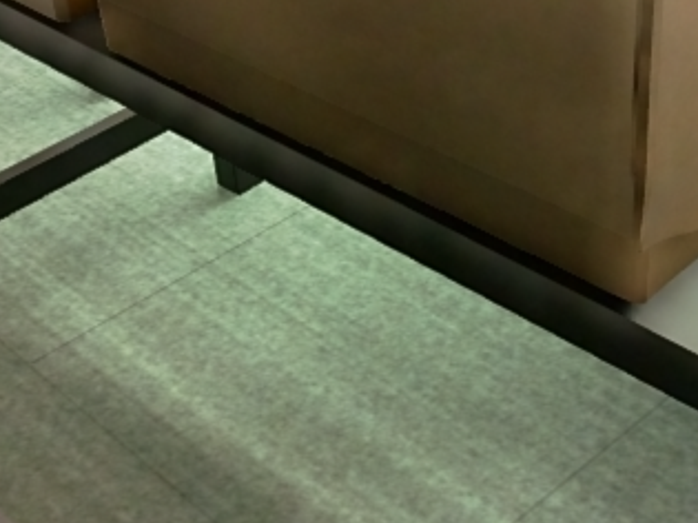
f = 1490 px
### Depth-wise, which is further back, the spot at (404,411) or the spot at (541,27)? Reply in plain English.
The spot at (404,411) is farther.

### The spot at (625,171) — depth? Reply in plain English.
The camera is 0.46 m from the spot at (625,171).

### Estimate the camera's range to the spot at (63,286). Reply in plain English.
About 1.63 m from the camera.

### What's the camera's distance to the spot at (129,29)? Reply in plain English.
Roughly 0.65 m from the viewpoint.

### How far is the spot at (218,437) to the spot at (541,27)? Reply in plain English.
1.00 m or so.

